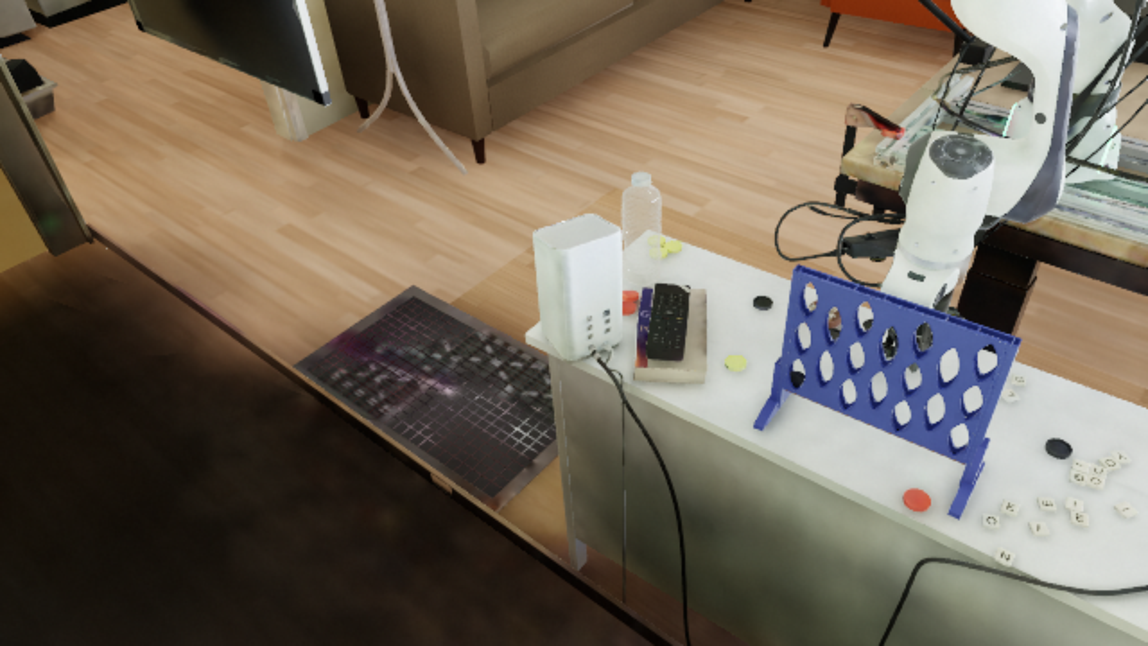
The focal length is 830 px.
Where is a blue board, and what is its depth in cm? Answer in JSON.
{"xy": [921, 431], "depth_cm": 102.6}
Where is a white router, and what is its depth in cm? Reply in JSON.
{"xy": [578, 305], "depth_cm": 119.1}
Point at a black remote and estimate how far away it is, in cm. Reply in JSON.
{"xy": [664, 320], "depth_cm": 124.9}
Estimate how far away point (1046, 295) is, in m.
2.259
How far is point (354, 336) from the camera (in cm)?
230.9
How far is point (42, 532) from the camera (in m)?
1.864
